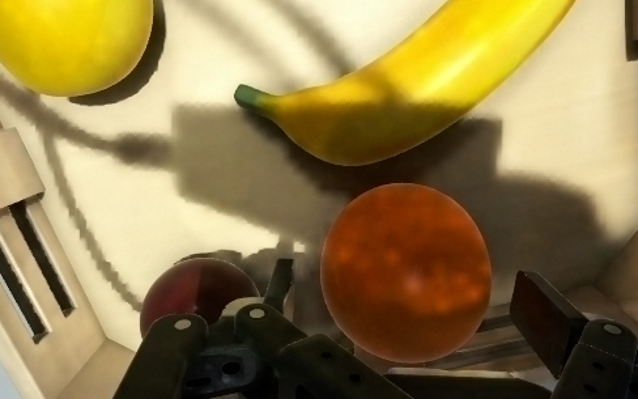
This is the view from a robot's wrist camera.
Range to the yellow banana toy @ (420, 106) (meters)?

The distance between the camera and the yellow banana toy @ (420, 106) comes out to 0.147 m.

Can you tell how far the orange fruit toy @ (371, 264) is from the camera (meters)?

The camera depth at the orange fruit toy @ (371, 264) is 0.139 m.

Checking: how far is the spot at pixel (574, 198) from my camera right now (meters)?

Measured from the camera, the spot at pixel (574, 198) is 0.192 m away.

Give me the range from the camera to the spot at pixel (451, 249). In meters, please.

Relative to the camera, the spot at pixel (451, 249) sits at a depth of 0.139 m.

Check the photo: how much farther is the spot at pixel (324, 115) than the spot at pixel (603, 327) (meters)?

The difference in camera distance, the spot at pixel (324, 115) minus the spot at pixel (603, 327), is 0.047 m.

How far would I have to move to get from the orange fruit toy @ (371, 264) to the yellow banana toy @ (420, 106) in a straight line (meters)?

Between the orange fruit toy @ (371, 264) and the yellow banana toy @ (420, 106), the distance is 0.060 m.

